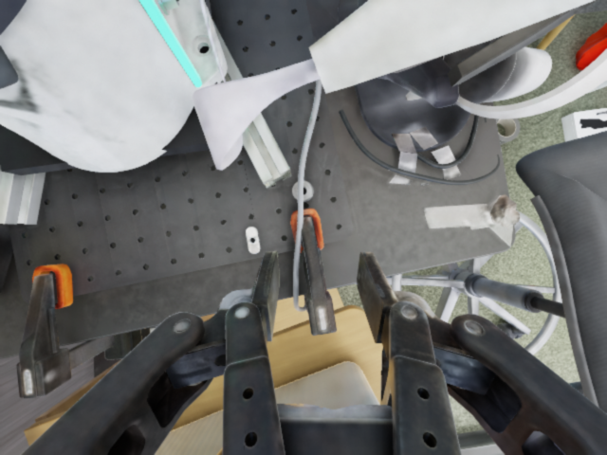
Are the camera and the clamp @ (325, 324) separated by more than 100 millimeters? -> Yep
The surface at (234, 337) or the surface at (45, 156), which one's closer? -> The surface at (234, 337)
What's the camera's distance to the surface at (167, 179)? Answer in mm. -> ~227 millimeters
